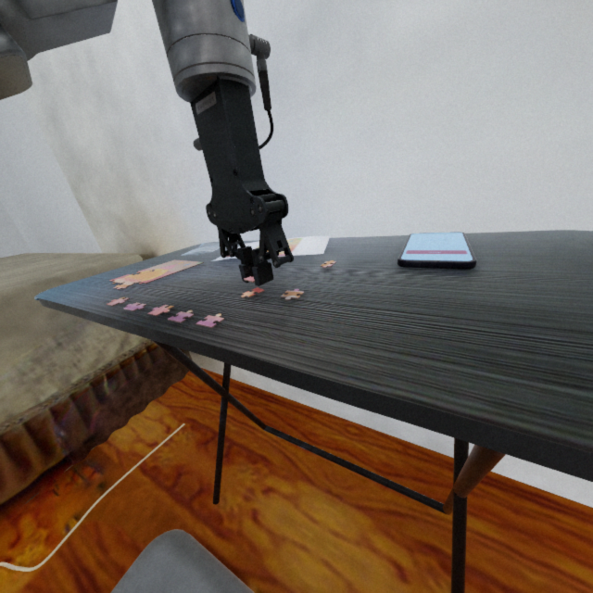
Query: How far away from the viewer does the phone at pixel (447, 248) sit?
Result: Somewhere near 0.287 meters.
Query: What distance is the partly assembled puzzle at pixel (149, 271) from the camera at?
Result: About 0.413 meters.
Query: How far off is the white reference picture sheet at pixel (316, 246) from whoever took this picture?
Result: It's 0.435 meters away.
Query: Tell me the distance from the viewpoint to the spot at (246, 57).
Result: Looks like 0.148 meters.
